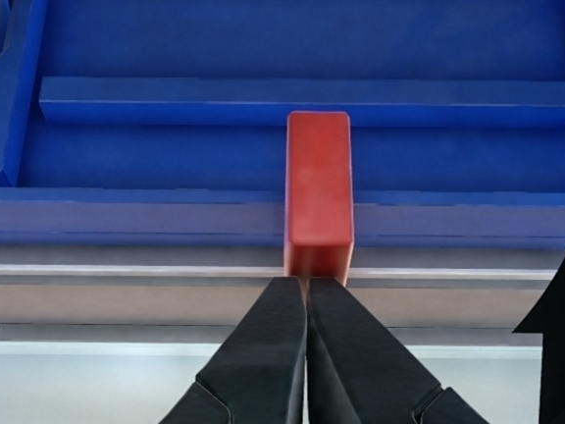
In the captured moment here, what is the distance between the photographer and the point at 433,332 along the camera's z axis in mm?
181

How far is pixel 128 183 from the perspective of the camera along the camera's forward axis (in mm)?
162

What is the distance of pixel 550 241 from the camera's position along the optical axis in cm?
16.0

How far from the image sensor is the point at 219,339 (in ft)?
0.59

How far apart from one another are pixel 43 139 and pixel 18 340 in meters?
0.04

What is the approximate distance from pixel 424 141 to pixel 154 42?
60mm

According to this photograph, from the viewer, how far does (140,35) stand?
179 millimetres

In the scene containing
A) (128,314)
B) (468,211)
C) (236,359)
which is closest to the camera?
(236,359)

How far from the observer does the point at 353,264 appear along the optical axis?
0.16m

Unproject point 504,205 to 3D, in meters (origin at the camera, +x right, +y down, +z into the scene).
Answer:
(0.039, -0.001, 0.148)

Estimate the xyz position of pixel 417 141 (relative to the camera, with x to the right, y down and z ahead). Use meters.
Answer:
(0.027, -0.014, 0.167)

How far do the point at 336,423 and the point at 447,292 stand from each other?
0.240 ft

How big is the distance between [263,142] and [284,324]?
6.8cm

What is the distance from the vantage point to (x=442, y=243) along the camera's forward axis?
0.528 feet

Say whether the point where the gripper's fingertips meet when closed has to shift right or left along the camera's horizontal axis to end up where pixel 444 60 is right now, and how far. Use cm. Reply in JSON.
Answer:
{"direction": "right", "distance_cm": 3.0}

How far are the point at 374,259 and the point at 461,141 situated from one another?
0.097ft

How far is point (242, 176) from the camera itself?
163 mm

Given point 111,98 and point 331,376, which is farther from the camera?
point 111,98

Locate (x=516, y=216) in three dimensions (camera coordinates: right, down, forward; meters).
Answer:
(0.042, 0.001, 0.151)

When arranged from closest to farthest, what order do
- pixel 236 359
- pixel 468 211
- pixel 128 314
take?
pixel 236 359, pixel 468 211, pixel 128 314

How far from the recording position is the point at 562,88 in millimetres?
164

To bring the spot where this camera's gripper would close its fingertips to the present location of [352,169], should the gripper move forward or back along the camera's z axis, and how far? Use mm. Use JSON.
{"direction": "forward", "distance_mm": 39}

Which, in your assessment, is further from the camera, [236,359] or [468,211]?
[468,211]

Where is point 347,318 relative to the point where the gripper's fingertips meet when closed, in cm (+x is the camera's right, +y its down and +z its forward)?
(0.4, -0.1, -1.8)

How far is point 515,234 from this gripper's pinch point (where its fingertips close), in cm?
5.2
